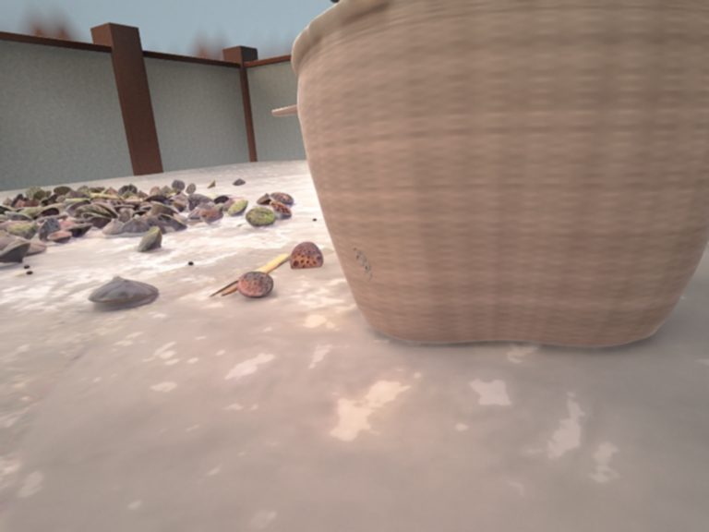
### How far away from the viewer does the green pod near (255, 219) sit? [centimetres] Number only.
169.9

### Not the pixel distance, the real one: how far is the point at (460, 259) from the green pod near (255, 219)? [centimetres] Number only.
122.8

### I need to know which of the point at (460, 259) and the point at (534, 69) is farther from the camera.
point at (460, 259)

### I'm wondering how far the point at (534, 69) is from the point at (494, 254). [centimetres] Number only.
21.6

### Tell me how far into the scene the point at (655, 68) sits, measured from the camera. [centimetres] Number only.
46.7

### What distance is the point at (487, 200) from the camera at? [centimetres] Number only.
54.5

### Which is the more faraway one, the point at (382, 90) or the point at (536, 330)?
point at (536, 330)

